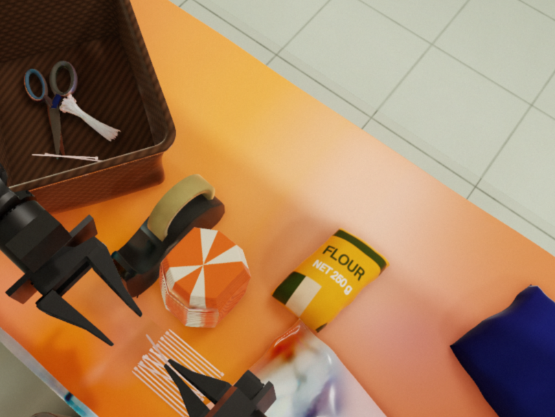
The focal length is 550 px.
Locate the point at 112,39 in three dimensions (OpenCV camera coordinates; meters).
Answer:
(-0.286, -0.291, 0.931)

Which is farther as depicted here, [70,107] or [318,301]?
[70,107]

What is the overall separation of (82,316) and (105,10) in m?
0.585

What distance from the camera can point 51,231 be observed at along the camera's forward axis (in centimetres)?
43.3

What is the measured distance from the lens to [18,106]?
861mm

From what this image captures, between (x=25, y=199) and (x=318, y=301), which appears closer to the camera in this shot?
(x=25, y=199)

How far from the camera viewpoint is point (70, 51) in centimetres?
91.2

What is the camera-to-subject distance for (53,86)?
865 millimetres

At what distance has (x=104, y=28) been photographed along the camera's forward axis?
3.002 ft

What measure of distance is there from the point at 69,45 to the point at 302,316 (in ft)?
1.956

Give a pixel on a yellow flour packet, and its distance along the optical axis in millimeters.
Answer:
(315,283), 753 millimeters

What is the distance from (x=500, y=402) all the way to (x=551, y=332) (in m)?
0.116

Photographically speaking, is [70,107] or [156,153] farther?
[70,107]

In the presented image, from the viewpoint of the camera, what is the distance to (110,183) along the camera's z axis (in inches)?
30.09

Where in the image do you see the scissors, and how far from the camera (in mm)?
(53,118), 846 mm

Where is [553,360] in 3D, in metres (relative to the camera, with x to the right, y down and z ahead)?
(0.355, 0.196, 0.738)

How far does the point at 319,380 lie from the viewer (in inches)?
28.31

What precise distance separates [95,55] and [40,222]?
560 millimetres

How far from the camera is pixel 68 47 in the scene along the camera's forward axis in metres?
0.916
